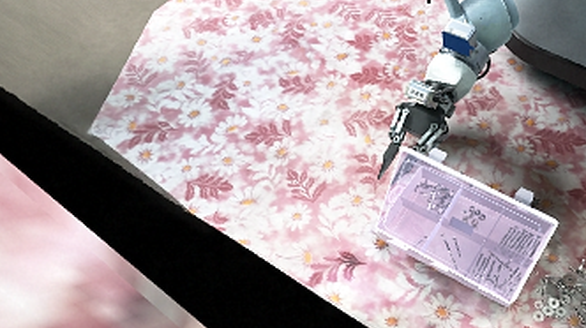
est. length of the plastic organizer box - 23.9 centimetres
